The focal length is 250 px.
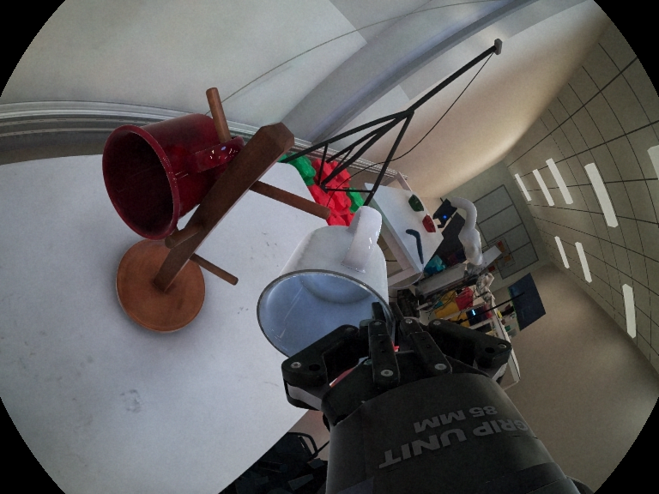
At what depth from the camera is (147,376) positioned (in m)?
0.24

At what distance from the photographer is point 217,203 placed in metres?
0.19

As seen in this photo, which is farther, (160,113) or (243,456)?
(160,113)

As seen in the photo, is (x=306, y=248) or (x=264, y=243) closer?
(x=306, y=248)

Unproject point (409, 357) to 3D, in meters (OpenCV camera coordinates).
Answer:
(0.042, 0.058, 0.119)

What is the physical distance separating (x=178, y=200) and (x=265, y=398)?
0.36 meters

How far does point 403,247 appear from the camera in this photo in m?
1.28

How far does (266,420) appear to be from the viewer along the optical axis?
339 millimetres

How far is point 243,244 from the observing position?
0.49 meters

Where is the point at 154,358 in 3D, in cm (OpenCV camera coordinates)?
(-24.6, 15.7, 26.4)

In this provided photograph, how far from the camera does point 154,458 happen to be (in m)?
0.18

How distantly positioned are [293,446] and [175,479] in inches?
23.94

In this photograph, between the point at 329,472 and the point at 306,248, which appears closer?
the point at 329,472

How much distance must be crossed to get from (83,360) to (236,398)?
24.0cm

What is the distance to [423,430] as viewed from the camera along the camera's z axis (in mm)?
48

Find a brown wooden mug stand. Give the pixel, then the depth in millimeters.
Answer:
(161, 280), 283 millimeters

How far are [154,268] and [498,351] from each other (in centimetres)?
40.5

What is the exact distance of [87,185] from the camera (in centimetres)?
26.9
